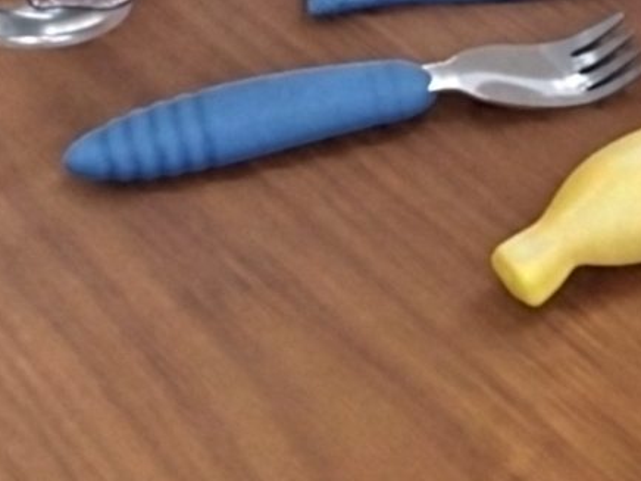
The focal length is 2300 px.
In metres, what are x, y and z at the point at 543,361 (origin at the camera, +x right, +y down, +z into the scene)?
(0.048, 0.026, 0.499)

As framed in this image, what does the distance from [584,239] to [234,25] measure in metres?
0.138

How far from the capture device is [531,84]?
56.4 cm

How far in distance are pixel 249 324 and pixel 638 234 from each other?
88 millimetres

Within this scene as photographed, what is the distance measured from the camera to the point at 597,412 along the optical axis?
1.596ft

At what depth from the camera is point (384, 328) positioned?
0.511 metres

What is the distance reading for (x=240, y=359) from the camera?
0.509 metres

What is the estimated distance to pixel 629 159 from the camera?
0.502 metres

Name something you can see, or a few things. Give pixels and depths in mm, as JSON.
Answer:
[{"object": "blue-handled fork", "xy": [341, 88], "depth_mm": 553}]

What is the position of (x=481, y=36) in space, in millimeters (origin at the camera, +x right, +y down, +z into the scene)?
(41, -52, 585)

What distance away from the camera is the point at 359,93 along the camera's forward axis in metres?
0.553

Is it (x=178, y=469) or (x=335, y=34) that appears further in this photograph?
(x=335, y=34)

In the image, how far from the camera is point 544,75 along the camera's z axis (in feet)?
1.862

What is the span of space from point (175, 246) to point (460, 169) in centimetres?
7.0

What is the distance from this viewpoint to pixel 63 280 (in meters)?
0.534

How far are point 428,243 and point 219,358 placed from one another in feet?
0.188
